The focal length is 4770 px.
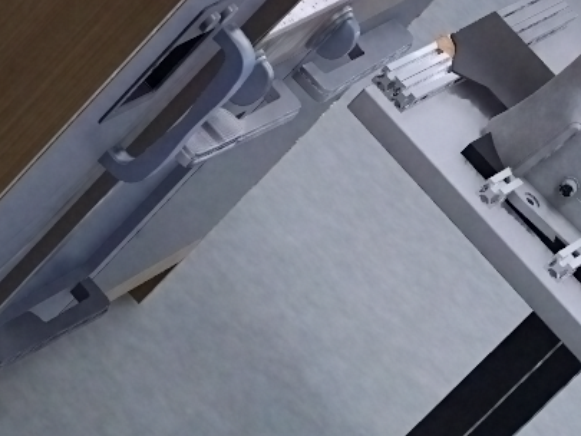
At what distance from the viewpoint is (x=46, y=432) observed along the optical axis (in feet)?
15.056

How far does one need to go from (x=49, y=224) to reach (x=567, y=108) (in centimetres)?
45.6

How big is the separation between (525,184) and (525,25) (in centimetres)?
27.5

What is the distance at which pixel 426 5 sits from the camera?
4.675 meters

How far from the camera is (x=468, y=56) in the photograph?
13.570 ft

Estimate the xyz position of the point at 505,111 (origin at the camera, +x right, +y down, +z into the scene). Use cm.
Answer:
(18.5, -9.2, 410.5)

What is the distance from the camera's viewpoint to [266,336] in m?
5.016

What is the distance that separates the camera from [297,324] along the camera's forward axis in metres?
5.080

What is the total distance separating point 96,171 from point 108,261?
0.415 m

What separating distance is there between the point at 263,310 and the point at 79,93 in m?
1.343

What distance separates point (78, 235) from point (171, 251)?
47.1 cm

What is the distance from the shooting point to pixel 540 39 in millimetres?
4310

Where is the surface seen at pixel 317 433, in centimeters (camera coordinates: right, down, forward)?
(2.8, 22.4, 494.6)

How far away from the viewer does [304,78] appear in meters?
4.369

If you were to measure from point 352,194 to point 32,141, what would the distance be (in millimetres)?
1650

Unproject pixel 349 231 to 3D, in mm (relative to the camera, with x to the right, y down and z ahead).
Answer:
(66, 15, 5313)

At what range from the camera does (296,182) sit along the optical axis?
5308 mm

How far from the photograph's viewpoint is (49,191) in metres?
3.947
